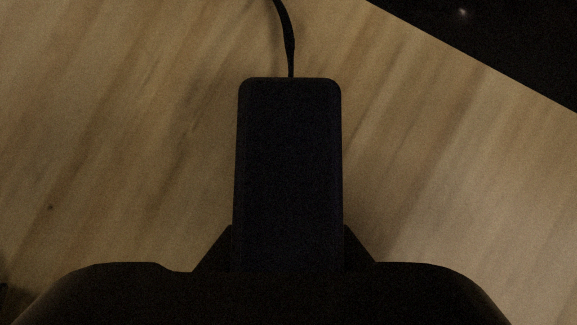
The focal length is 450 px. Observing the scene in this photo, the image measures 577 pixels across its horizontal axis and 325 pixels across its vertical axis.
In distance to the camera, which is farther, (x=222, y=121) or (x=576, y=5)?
(x=576, y=5)

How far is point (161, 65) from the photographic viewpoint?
190 mm

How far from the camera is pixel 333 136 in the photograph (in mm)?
123

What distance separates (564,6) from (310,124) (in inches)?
46.13

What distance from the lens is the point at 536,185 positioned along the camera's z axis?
19.0 cm

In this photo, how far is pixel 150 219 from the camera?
189 millimetres

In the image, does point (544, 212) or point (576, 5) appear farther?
point (576, 5)

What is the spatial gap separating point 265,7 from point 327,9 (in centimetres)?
2.7

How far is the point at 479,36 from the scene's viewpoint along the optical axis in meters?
1.041

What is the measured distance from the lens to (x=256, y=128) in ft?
0.407

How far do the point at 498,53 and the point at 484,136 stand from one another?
97.4 centimetres

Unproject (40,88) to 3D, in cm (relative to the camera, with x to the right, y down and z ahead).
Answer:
(-10.6, -3.2, 19.0)

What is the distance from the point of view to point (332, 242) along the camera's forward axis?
11.6cm

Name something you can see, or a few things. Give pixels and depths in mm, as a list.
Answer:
- black power adapter (305, 157): 122 mm

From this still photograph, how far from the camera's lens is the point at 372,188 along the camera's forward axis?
0.621 feet

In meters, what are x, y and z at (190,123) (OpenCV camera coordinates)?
(-0.042, -0.016, 0.190)

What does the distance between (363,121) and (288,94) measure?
0.071 meters
